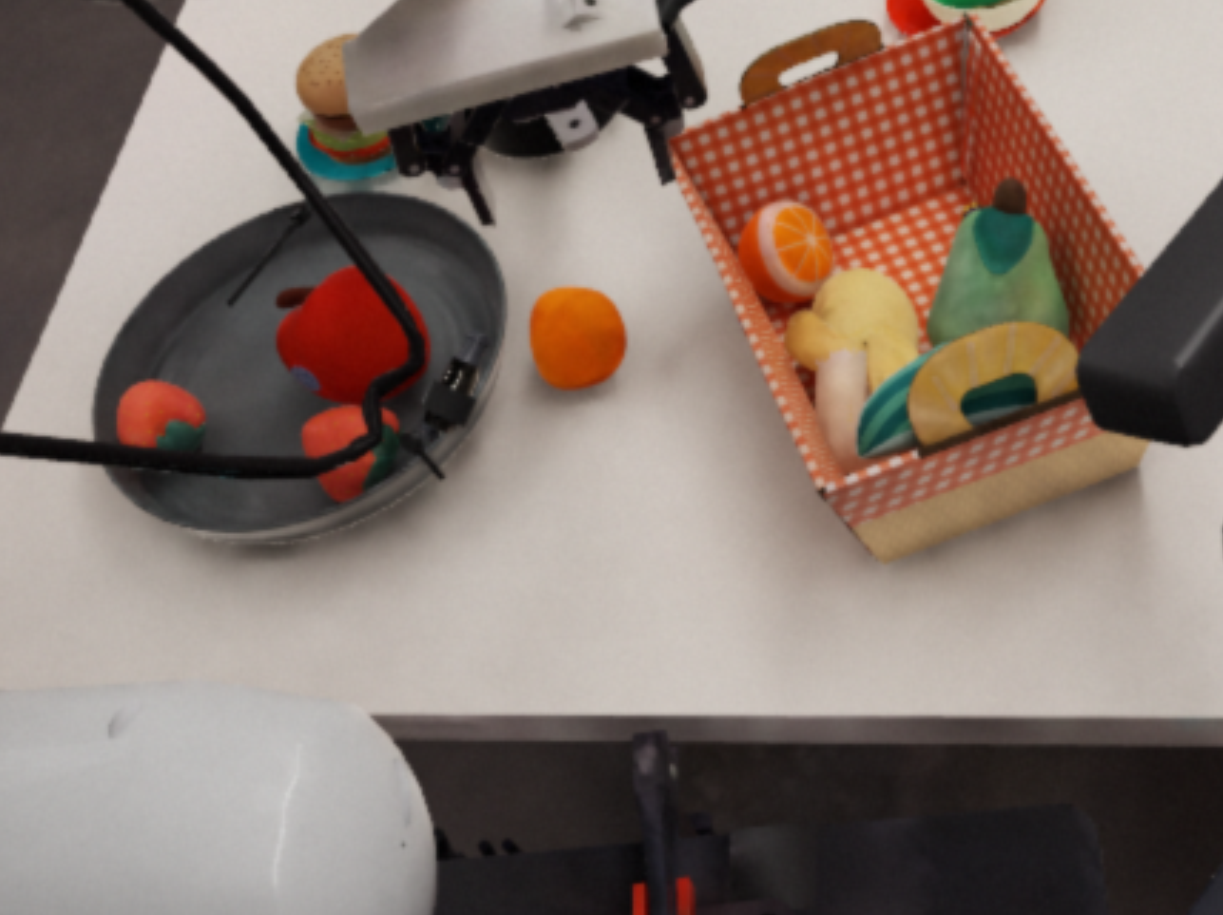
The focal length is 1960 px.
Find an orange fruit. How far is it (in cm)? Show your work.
Position in the image: (571, 340)
Edge pixels: (578, 288), (578, 390)
Apparent size = 390 - 288 = 102 px
Actual size ≈ 5.5 cm
Depth = focal length * actual size / apparent size = 1960 * 5.5 / 102 = 105.7 cm
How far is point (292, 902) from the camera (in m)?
0.49
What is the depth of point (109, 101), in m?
2.67
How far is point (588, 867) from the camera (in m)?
0.95
